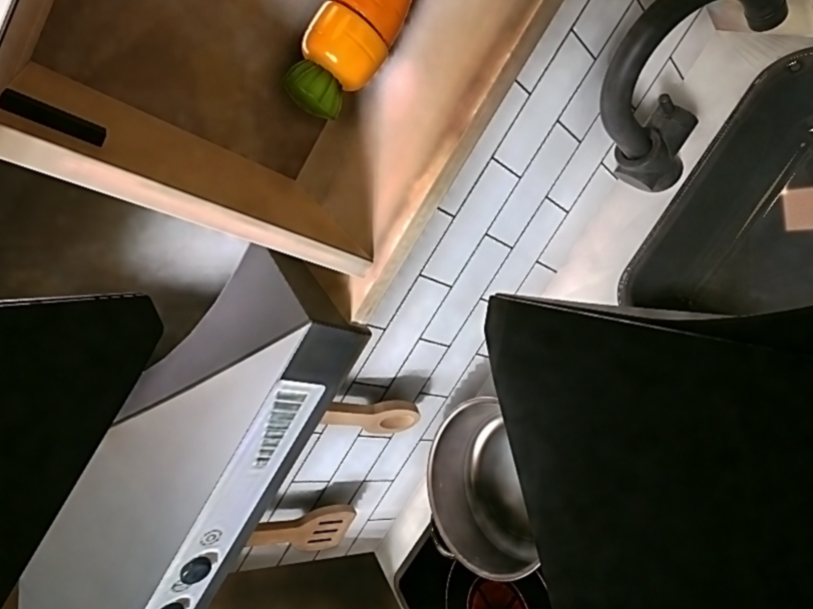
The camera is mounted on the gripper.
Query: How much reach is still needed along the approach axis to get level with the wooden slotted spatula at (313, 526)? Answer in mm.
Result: Approximately 77 mm.
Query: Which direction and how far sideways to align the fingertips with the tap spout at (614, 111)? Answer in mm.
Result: Probably 160 mm right.
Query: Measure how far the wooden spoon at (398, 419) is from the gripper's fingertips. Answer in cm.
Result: approx 29.4 cm
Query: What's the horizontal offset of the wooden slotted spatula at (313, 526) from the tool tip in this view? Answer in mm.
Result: For the wooden slotted spatula at (313, 526): 52 mm left.
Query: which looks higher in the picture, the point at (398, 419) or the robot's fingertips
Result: In the picture, the robot's fingertips appear higher than the point at (398, 419).
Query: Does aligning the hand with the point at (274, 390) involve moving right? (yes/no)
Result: no
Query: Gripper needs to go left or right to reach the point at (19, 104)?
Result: Confirmed: left.
